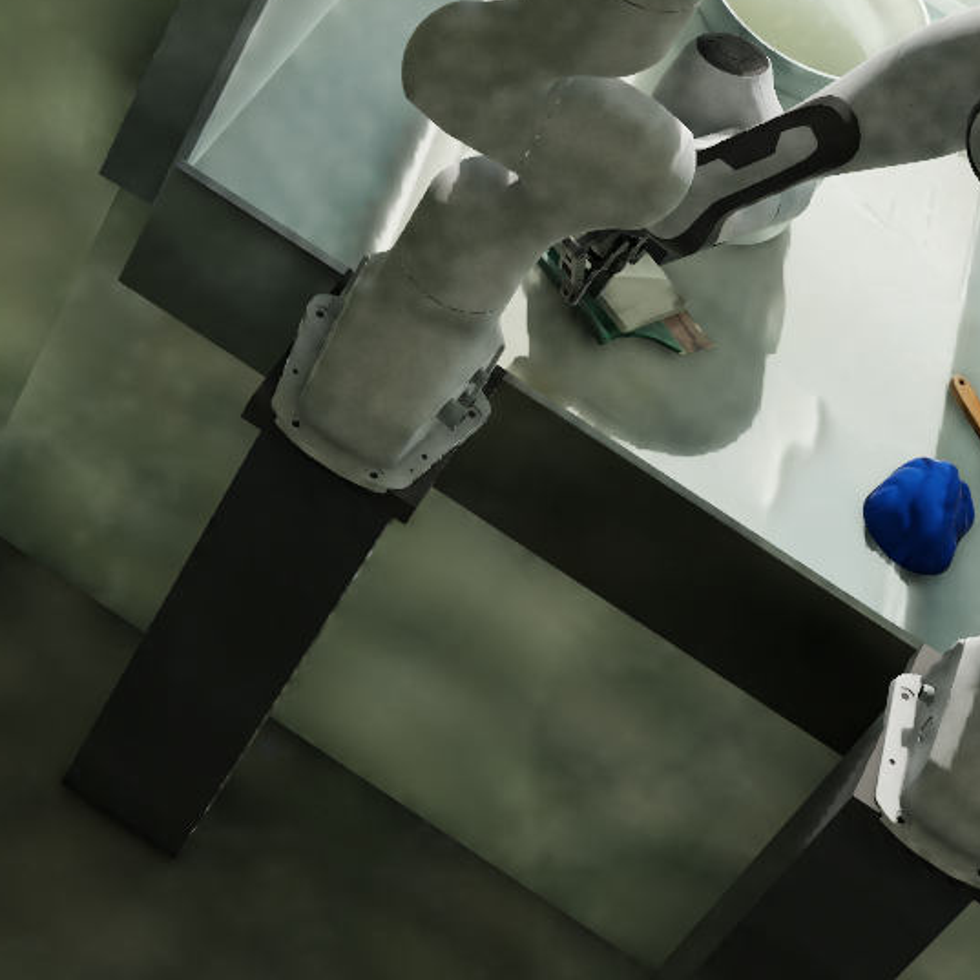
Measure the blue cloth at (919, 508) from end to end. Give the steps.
True span ≈ 9.3 cm
Edge pixels: (887, 476), (956, 545)
Span in pixels = √((956 - 887)² + (545 - 476)²) = 98 px
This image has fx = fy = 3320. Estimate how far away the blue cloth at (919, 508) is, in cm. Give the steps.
Depth = focal length × true span / span in pixels = 3320 × 9.3 / 98 = 315.1 cm
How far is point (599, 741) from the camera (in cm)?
334.3
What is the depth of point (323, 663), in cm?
345.9
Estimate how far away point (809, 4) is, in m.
3.410
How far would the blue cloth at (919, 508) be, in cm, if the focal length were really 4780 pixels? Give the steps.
Depth = focal length × true span / span in pixels = 4780 × 9.3 / 98 = 453.6 cm
